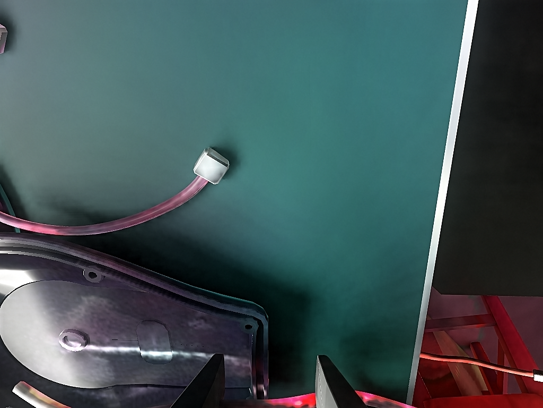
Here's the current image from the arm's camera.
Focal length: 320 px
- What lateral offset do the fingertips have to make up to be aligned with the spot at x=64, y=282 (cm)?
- 6.6 cm left
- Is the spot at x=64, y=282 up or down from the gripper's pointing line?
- up
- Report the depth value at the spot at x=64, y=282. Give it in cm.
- approx. 10.2 cm
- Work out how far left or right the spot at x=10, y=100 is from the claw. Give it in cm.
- 6.9 cm left
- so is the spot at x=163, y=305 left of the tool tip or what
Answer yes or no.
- yes
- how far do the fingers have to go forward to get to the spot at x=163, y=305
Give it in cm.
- approx. 0.7 cm
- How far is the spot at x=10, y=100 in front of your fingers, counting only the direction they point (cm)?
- approx. 0.9 cm
